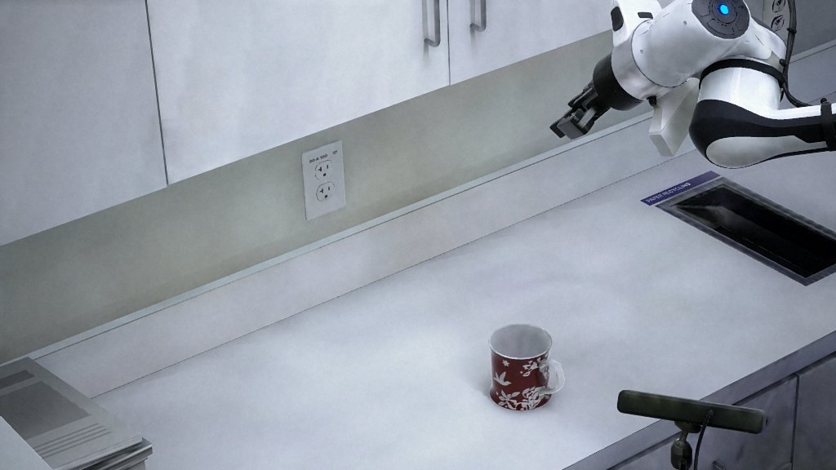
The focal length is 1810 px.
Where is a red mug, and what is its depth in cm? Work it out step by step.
Pixel: (531, 377)
Edges: (525, 323), (527, 410)
Size in the image = √((527 - 525)² + (410 - 323)²) = 87 px
Real size ≈ 12.8 cm
Distance from the camera = focal length · real size / size in the image = 1810 · 12.8 / 87 = 266.3 cm
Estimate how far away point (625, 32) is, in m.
2.213
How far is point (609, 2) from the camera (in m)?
2.605
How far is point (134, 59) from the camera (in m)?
2.151
